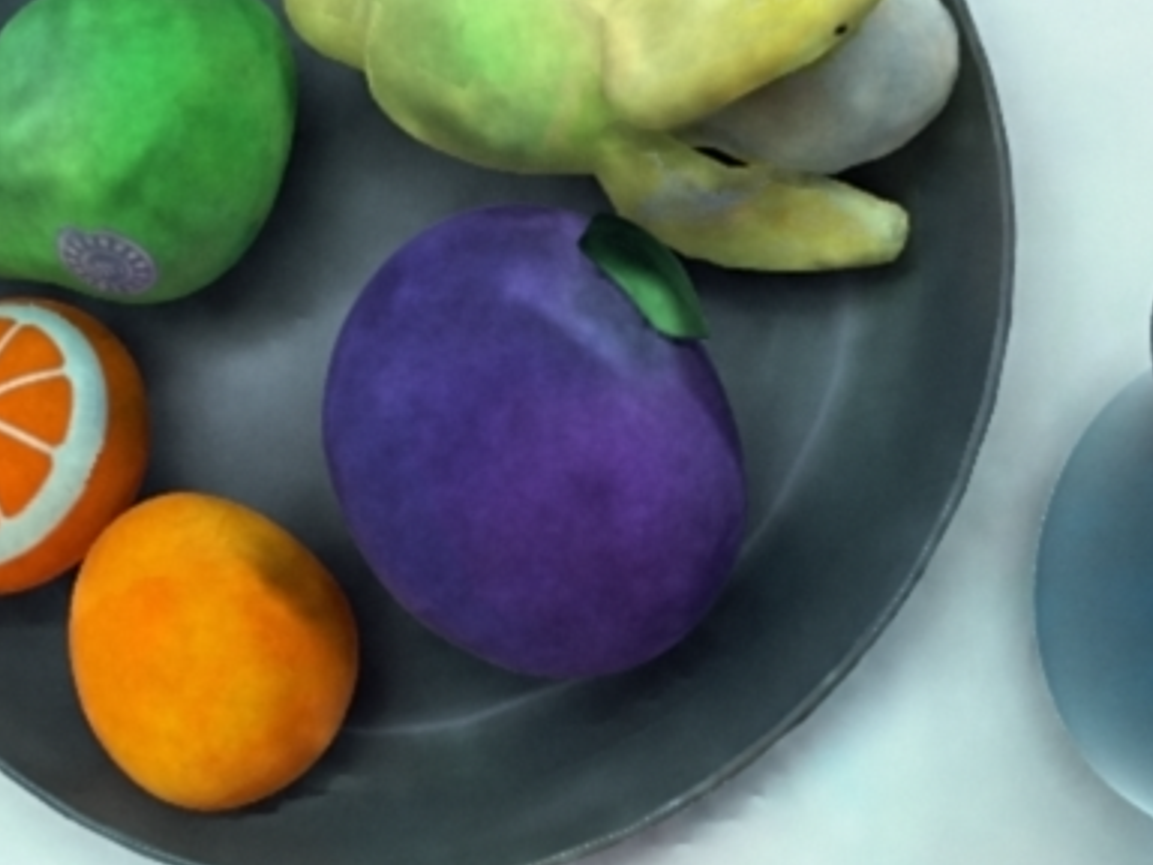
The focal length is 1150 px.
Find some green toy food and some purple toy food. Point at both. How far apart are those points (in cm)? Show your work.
Green toy food: at (97, 136), depth ≈ 17.1 cm
Purple toy food: at (481, 400), depth ≈ 16.7 cm
Gap across the image ≈ 8.1 cm
Depth gap = 17.1 − 16.7 = 0.4 cm
Total distance = √(gap across the image² + depth gap²) = √(8.1² + 0.4²) = 8.1 cm
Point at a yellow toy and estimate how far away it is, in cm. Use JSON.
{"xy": [641, 49], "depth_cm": 16.9}
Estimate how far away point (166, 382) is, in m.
0.224
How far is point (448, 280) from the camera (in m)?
0.175
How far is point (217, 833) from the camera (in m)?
0.192
